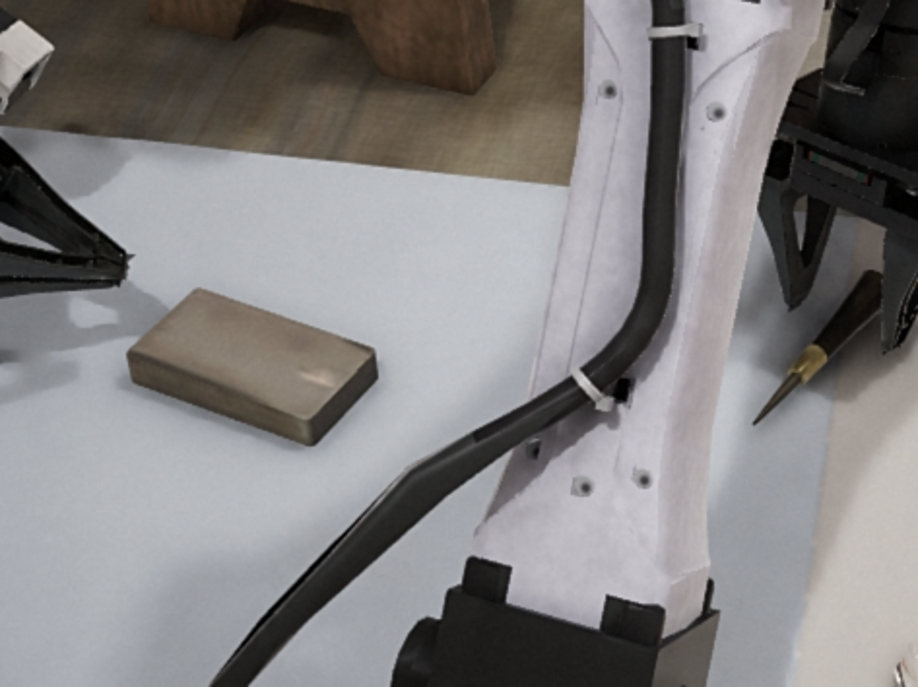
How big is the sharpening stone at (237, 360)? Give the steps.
True span ≈ 10.1 cm
Endpoints: (150, 330), (356, 402)
Span in the image = √((356 − 150)² + (402 − 330)²) = 218 px
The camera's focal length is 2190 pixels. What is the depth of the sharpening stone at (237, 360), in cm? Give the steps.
Depth = focal length × true span ÷ span in the image = 2190 × 10.1 ÷ 218 = 101.5 cm
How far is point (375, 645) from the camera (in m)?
0.85
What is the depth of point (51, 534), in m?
0.90
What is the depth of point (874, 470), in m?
0.92
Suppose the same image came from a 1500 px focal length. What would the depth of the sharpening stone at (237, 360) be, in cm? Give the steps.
Depth = focal length × true span ÷ span in the image = 1500 × 10.1 ÷ 218 = 69.5 cm
